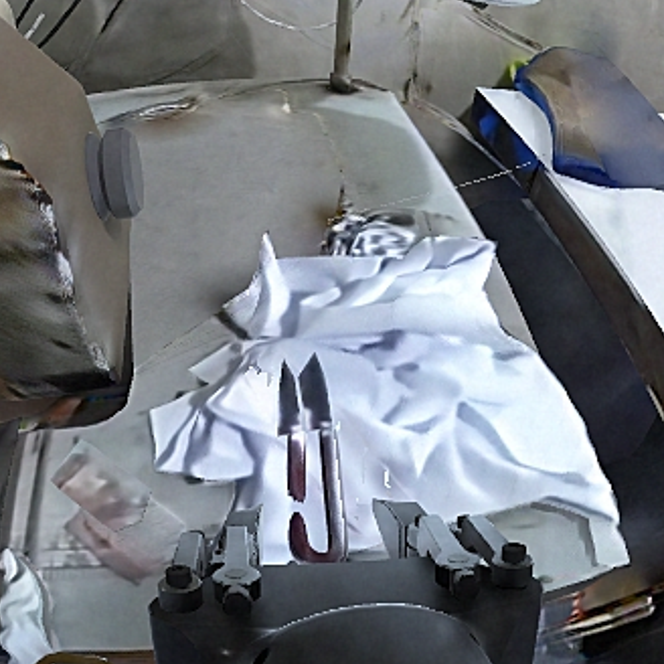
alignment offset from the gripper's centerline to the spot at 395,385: 4.0 cm right; 5.1 cm up.
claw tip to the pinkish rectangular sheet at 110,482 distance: 9.7 cm.
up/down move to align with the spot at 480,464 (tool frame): 1.4 cm up.
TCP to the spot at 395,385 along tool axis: 3.2 cm.
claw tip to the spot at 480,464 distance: 7.9 cm.
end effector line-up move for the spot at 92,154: 11.5 cm left; 17.0 cm up.
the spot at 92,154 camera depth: 25.8 cm.
